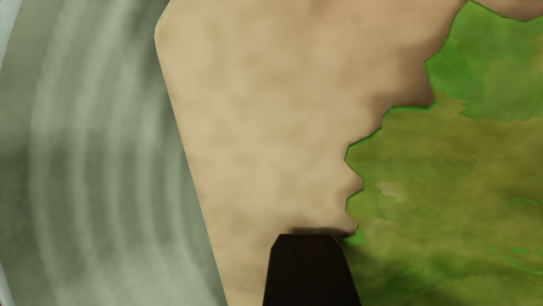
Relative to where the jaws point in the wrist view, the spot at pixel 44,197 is 0.6 in up.
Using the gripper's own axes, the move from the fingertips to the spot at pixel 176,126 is 1.1 in to the left, 0.9 in up and 0.9 in forward.
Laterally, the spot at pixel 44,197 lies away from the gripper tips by 2.0 in to the left.
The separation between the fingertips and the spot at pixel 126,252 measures 1.7 in.
